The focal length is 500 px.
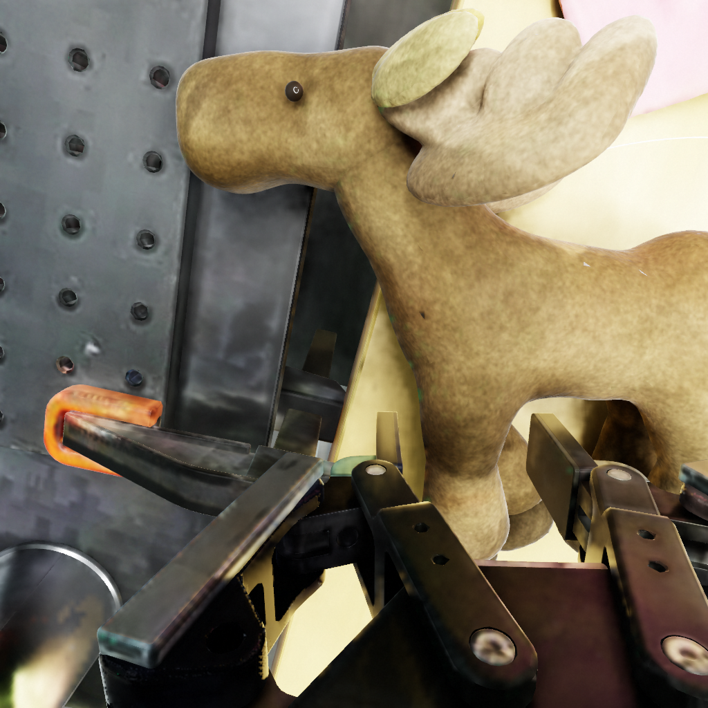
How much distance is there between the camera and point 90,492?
0.213 metres

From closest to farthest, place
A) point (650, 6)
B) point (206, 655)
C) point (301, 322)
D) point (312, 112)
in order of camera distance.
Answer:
point (206, 655), point (312, 112), point (650, 6), point (301, 322)

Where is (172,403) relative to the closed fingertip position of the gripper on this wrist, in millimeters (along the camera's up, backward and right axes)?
(9, -27, -107)

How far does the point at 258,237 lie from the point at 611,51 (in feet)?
0.405

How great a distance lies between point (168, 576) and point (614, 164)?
18.7cm

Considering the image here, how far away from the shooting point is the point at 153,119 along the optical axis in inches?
6.38

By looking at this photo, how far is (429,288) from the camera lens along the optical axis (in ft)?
0.437

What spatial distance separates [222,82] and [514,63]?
2.95 inches

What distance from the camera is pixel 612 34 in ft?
0.311

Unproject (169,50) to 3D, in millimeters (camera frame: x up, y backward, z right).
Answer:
(94, -157, -58)

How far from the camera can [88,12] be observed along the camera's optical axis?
154mm

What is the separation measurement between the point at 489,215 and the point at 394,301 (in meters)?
0.034

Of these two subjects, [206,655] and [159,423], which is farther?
[159,423]

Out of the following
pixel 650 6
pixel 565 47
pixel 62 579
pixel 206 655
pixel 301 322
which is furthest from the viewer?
pixel 301 322

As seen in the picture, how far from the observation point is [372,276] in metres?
0.921

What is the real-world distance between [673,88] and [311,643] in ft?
0.867

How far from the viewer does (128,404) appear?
17.8 cm

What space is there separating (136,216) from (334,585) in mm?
173

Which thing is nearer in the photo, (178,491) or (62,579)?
(178,491)

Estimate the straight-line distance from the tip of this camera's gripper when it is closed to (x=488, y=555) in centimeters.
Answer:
4.1

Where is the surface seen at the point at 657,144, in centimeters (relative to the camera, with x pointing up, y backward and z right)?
(7.3, -17.6, 10.6)

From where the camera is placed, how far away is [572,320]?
0.428 feet

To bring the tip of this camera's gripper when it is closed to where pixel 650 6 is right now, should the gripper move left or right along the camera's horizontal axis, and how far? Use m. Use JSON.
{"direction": "right", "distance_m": 0.058}

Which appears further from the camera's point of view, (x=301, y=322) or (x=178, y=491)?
(x=301, y=322)

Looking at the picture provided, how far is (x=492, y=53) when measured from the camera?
0.361 ft

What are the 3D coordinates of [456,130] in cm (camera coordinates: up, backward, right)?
(5.0, -11.3, 2.3)

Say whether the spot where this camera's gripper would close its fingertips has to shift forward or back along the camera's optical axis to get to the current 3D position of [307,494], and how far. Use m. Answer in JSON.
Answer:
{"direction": "back", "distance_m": 0.057}
